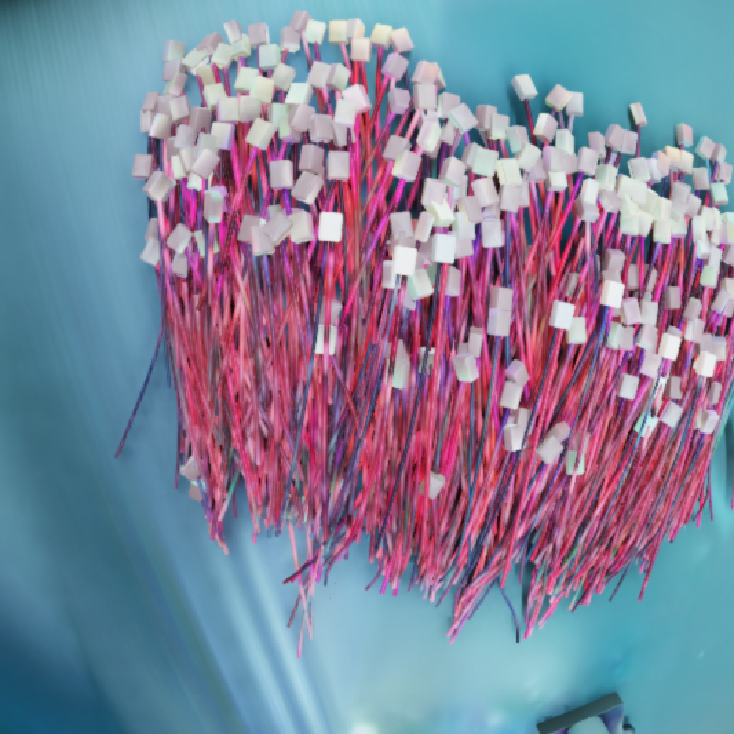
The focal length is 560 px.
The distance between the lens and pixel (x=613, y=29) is 127 millimetres.
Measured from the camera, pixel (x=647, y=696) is 181 millimetres away.
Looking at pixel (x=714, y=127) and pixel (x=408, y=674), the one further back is pixel (x=408, y=674).
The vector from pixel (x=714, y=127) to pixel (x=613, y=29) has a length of 42 millimetres.
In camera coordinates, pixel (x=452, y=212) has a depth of 114 millimetres.
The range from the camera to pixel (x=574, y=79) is 129 millimetres.
